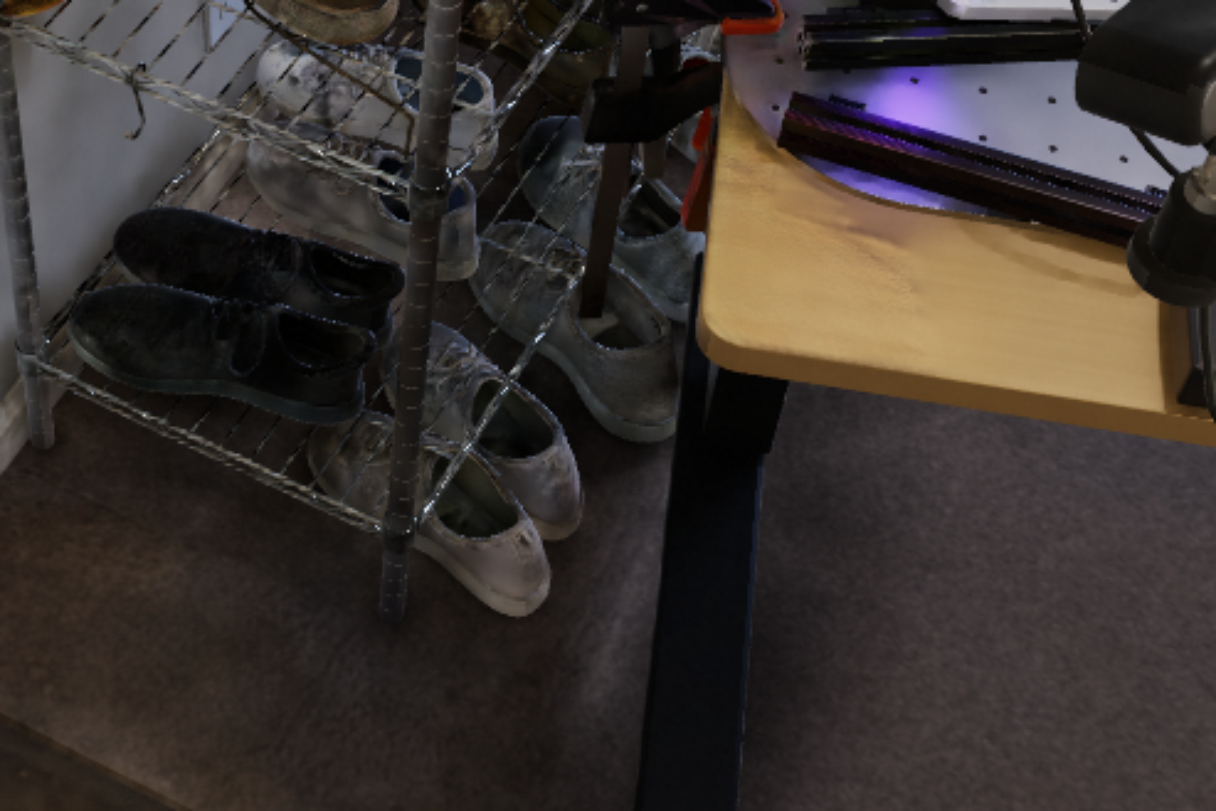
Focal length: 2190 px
In real life, the black shoe at pixel (181,356) is about 0.27 metres long.
A string stretched from the metal wire shelf rack at pixel (405,452) to the black shoe at pixel (181,356) would measure 0.25 metres.
The camera depth at the metal wire shelf rack at pixel (405,452) is 1.77 metres.
